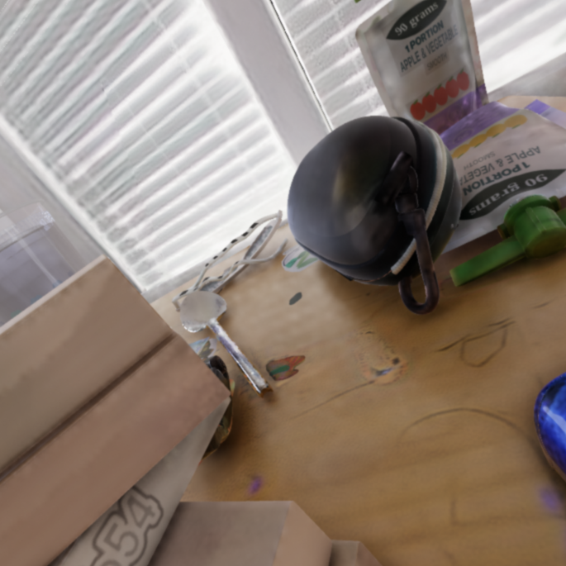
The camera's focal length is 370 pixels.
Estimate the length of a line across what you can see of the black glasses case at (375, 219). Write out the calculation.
True size ≈ 7.1 cm
Endpoints: (346, 278), (424, 124)
Size in pixels = sqrt((424 - 346)^2 + (278 - 124)^2) = 173 px
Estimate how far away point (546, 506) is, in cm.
7.8
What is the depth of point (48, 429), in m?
0.053
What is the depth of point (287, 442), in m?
0.136
